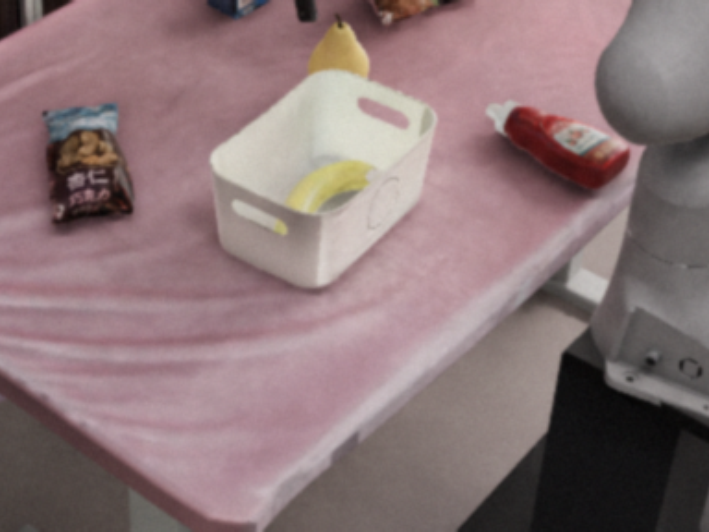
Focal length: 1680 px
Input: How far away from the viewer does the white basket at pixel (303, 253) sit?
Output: 1.71 metres
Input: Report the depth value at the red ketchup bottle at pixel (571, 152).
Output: 1.89 metres
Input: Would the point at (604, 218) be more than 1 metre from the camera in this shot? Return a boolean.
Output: True
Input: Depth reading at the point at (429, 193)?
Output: 1.88 metres
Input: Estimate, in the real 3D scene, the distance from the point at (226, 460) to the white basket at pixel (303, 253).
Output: 0.25 metres
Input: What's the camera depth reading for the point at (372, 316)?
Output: 1.72 metres
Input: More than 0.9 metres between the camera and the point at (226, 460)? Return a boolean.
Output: True
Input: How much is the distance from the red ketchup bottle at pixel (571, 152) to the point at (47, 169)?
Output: 0.59 metres
